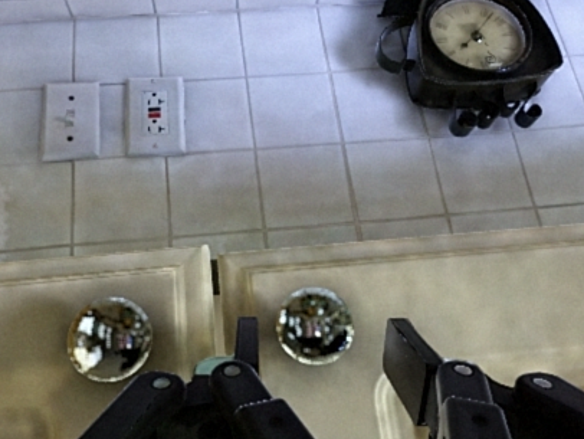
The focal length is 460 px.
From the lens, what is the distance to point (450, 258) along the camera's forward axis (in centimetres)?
21.6

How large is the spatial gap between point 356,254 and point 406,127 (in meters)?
0.449

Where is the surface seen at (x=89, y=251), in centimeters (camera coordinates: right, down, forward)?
(-23.1, 3.8, 51.2)

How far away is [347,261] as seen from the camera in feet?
0.697

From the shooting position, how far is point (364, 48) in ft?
2.232

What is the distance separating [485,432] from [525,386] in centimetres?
3.5

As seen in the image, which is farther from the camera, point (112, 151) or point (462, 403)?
point (112, 151)

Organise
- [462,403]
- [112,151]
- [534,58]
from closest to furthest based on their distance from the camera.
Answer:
[462,403] → [112,151] → [534,58]

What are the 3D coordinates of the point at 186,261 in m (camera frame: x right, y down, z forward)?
(-0.046, 0.019, 0.196)

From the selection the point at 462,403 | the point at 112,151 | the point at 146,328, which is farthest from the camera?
the point at 112,151

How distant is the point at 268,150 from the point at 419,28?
24.2 cm

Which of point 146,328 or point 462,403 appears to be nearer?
point 462,403

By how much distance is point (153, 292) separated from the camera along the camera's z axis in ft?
0.607

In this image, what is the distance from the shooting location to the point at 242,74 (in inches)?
25.29

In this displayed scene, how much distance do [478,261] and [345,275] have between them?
62 mm

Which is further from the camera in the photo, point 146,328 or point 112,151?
point 112,151

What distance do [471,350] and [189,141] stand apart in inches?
18.40

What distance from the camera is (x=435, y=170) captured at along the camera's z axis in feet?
1.989

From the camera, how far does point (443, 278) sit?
211mm

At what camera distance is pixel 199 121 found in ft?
1.981

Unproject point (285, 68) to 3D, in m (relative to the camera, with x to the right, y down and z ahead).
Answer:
(-0.011, -0.196, 0.653)

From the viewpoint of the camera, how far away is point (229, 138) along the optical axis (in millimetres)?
597

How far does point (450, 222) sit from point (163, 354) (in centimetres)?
47.1
